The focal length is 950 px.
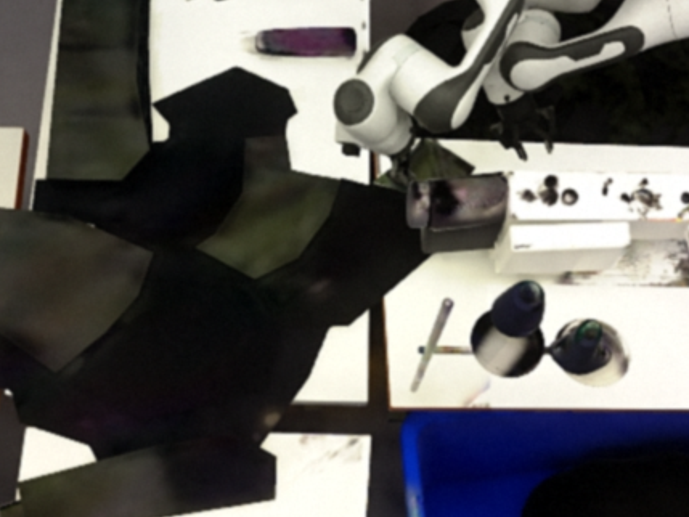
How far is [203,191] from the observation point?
6.922 ft

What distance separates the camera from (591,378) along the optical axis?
63.50 inches

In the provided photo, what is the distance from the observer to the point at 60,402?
1.960 m

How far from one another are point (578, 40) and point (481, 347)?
22.39 inches

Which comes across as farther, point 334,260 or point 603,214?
point 334,260

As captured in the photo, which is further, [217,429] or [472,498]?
[472,498]

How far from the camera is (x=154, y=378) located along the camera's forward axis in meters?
1.975

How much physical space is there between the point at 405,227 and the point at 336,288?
0.207 m

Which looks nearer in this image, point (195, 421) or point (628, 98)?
point (195, 421)

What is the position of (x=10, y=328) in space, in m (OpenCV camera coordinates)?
(-0.681, 0.142, 2.002)

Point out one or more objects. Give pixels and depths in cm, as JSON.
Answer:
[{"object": "white sewing machine", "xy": [636, 220], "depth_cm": 184.6}, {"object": "dark olive fabric scrap", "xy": [272, 217], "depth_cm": 209.5}, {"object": "purple elongated bar", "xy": [301, 37], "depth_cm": 220.7}]

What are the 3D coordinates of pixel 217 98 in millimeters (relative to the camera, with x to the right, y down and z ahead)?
(-287, -363, 2184)

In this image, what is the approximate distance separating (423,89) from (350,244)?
0.692 metres

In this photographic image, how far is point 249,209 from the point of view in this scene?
209.5 centimetres

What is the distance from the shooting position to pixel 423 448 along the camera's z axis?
225.9 centimetres

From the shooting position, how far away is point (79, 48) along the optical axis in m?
2.121

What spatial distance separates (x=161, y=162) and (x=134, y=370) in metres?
0.464

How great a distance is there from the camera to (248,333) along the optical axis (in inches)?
79.05
